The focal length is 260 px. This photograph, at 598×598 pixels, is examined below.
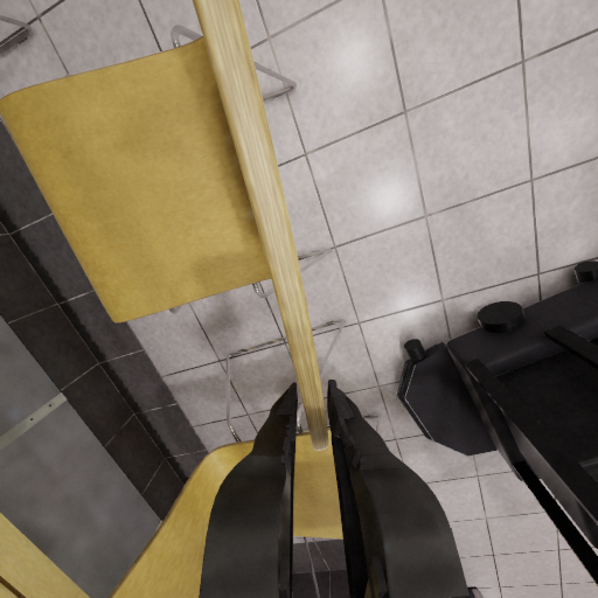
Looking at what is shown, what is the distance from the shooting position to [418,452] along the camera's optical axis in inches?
46.70

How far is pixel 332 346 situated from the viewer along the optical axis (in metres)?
0.848

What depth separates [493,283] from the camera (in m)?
0.891

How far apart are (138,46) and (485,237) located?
1.180 meters

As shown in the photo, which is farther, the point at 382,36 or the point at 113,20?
the point at 113,20

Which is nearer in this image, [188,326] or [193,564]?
[193,564]

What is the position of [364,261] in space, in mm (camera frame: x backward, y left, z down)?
(-908, -226, -130)

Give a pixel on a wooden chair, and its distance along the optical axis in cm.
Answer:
[131, 190], 45.6 cm

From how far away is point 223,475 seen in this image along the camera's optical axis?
70.7 centimetres

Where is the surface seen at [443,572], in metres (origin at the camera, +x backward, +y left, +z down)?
(-0.067, -0.037, 0.070)

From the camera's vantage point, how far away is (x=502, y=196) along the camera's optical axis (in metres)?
0.799

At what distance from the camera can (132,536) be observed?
1110 millimetres

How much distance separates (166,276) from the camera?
507mm

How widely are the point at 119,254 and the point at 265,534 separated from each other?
1.796 ft

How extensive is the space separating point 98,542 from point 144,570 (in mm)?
798

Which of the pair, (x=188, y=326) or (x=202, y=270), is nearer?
(x=202, y=270)

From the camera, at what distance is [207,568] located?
0.068m

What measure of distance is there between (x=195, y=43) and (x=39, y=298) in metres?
1.143
